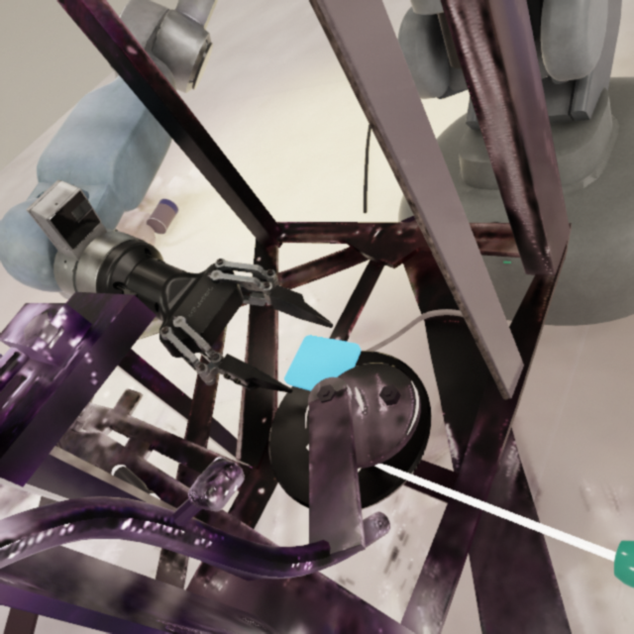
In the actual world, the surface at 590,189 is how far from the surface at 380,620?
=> approx. 79.6 cm
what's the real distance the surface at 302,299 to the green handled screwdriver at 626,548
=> approx. 26.8 cm
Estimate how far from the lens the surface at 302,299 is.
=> approx. 40.3 cm
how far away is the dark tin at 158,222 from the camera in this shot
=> approx. 197.8 cm
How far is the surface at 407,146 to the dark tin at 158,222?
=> approx. 192.6 cm
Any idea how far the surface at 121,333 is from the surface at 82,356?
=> approx. 1.4 cm
